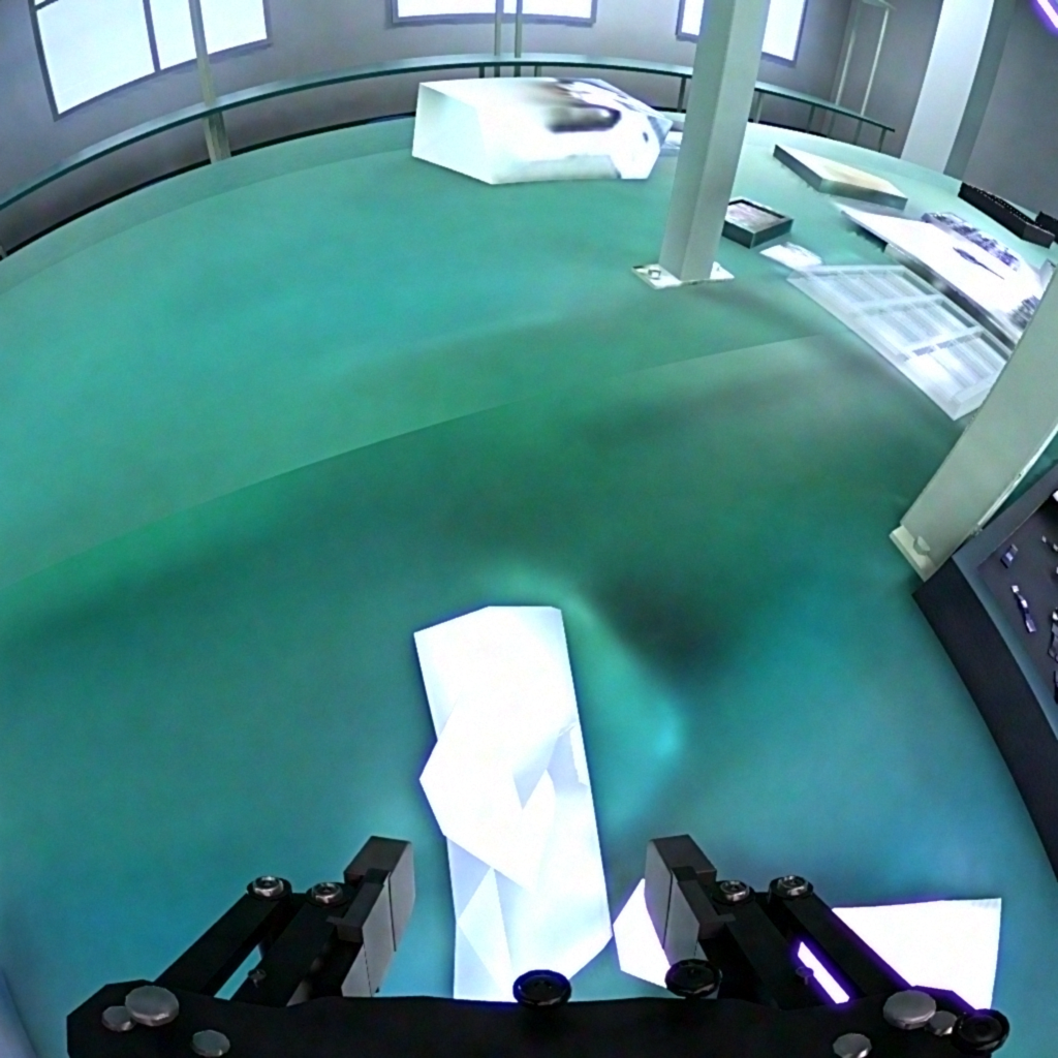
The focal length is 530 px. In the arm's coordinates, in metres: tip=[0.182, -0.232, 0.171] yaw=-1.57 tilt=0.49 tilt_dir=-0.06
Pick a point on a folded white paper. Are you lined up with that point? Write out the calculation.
Folded white paper: pixel (535, 895)
Where the gripper would land: (521, 870)
Gap right in the picture ~ 0.005 m
Gap up in the picture ~ -0.010 m
Picture right, in the arm's axes = (cos(yaw), sin(yaw)) = (cos(-1.57), sin(-1.57)) = (0.001, -1.000)
Picture up, in the arm's axes = (-sin(yaw), cos(yaw)) = (1.000, 0.001)
Move = gap right * picture right + gap up * picture up = 0.005 * (0.001, -1.000) + (-0.010) * (1.000, 0.001) = (-0.010, -0.005) m
Goal = tip + move = (0.182, -0.232) + (-0.010, -0.005) = (0.172, -0.237) m
Distance to move = sqrt((-0.010)**2 + (-0.005)**2) = 0.011 m
Lined up (within 0.02 m)? 0.011 < 0.02, so yes
